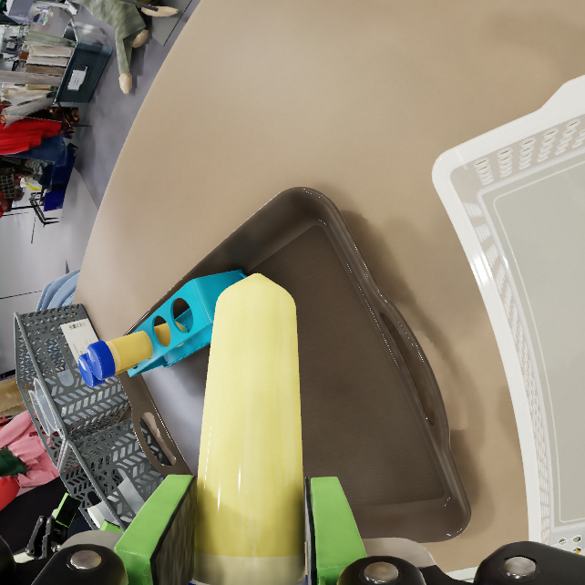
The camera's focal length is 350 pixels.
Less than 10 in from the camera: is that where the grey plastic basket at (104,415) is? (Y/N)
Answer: N
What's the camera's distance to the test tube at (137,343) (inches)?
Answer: around 11.3 in
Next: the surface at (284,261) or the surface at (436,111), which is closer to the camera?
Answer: the surface at (436,111)
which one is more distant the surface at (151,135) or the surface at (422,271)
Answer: the surface at (151,135)
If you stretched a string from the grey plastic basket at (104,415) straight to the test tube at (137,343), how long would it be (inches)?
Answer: around 9.9 in
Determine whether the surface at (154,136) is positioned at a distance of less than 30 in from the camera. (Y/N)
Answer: Y
